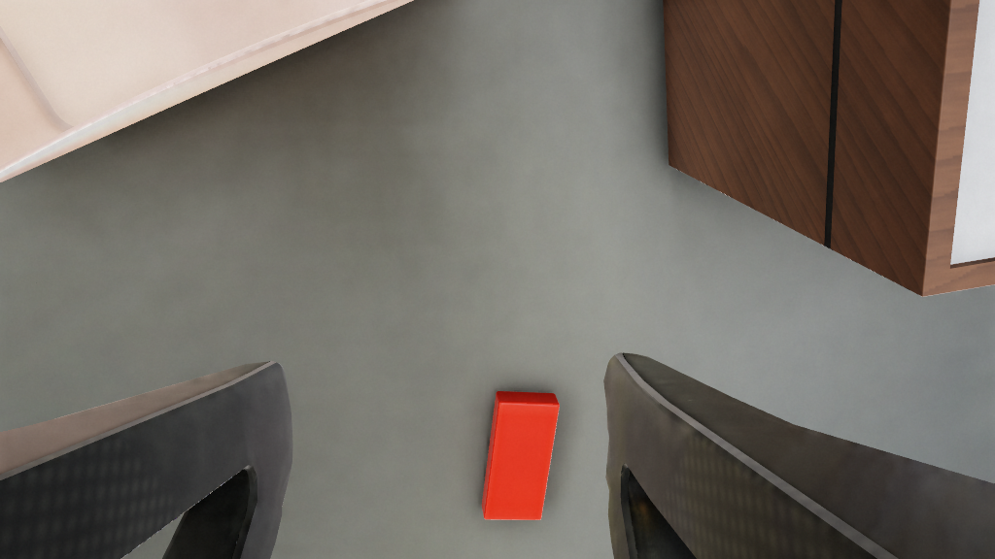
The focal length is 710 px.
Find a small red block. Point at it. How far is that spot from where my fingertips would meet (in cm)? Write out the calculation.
Where the fingertips would meet: at (447, 399), depth ≈ 9.1 cm
Small red block: at (522, 444), depth ≈ 22.1 cm
Ahead = object depth - fingertip depth = 22.1 - 9.1 = 13.0 cm
Right of the fingertips ≈ 1.4 cm
Down from the fingertips ≈ 3.6 cm
Distance = sqrt(ahead^2 + right^2 + down^2) = sqrt(13.0^2 + 1.4^2 + 3.6^2) = 13.6 cm
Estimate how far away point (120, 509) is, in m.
0.052
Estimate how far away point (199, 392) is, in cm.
6.8
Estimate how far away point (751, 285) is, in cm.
22.2
